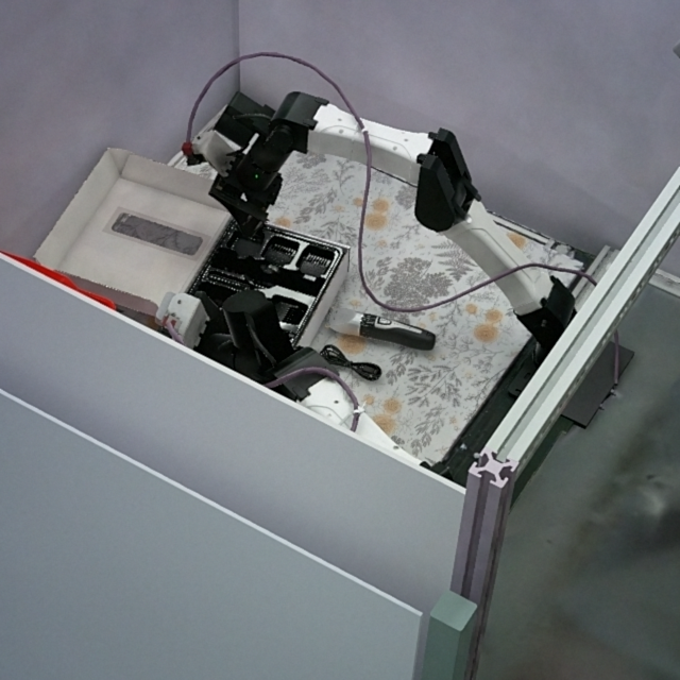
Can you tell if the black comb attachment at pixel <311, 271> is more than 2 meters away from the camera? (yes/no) Yes.
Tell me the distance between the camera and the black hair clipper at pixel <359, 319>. 2.73 meters, roughly.
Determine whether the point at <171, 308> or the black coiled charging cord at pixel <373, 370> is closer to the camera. The point at <171, 308> is the nearer one.
